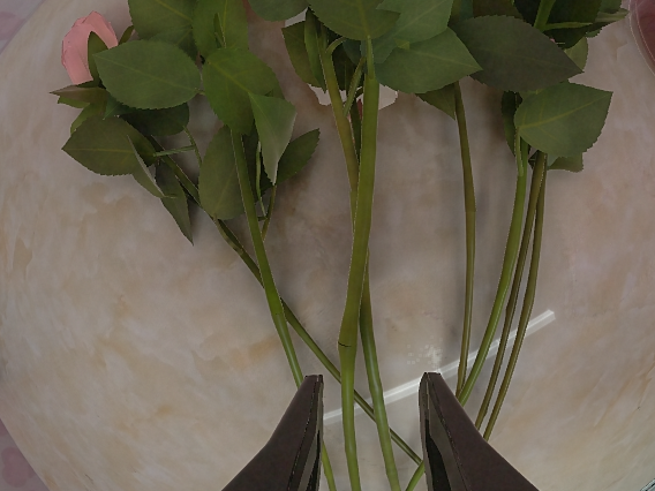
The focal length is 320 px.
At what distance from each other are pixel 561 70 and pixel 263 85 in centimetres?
12.3

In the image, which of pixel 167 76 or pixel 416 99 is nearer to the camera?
pixel 167 76

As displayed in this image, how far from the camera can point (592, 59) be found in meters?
0.12

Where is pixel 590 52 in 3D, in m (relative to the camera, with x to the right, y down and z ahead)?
(0.158, -0.117, 0.125)

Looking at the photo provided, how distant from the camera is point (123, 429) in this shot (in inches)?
7.43

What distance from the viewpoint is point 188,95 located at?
11.1 centimetres

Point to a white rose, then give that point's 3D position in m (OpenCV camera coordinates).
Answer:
(467, 186), at (0.057, -0.024, 0.121)

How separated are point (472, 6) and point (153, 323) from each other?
23.4 cm

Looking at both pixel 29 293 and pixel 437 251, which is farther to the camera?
pixel 29 293

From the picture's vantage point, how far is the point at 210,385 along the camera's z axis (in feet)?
0.57

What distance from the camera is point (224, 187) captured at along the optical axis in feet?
0.46

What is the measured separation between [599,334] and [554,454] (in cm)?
9.7

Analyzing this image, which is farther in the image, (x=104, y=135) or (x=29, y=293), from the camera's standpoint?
(x=29, y=293)

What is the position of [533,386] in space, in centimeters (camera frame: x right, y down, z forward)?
(11.9, 8.7, 15.3)

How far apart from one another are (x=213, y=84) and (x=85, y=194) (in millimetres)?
127

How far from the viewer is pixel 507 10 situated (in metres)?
0.09

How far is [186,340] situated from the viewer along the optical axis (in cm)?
17.0

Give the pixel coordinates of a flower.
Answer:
(559,164)

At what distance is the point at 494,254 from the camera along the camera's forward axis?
5.80 inches
